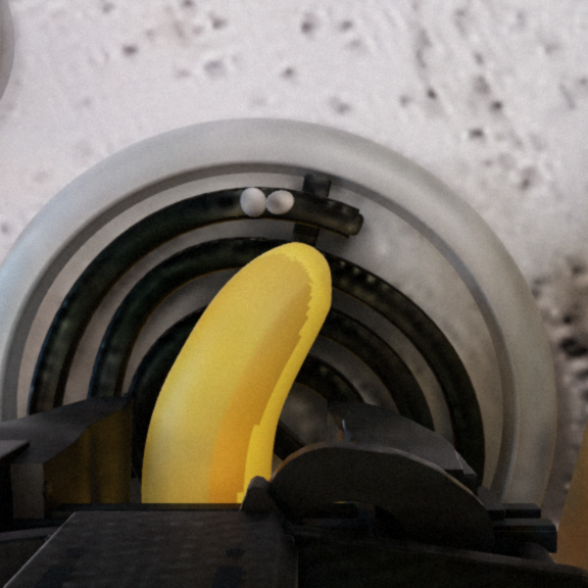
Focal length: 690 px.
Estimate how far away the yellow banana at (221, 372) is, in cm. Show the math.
Real size ≈ 2.2 cm
Edge pixels: (177, 357), (287, 395)
Size in the image = √((287 - 177)² + (395 - 357)²) = 116 px
Distance = focal length × real size / size in the image = 690 × 2.2 / 116 = 13.1 cm
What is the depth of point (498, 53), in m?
0.160
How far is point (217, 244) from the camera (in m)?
0.145
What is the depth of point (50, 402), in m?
0.147
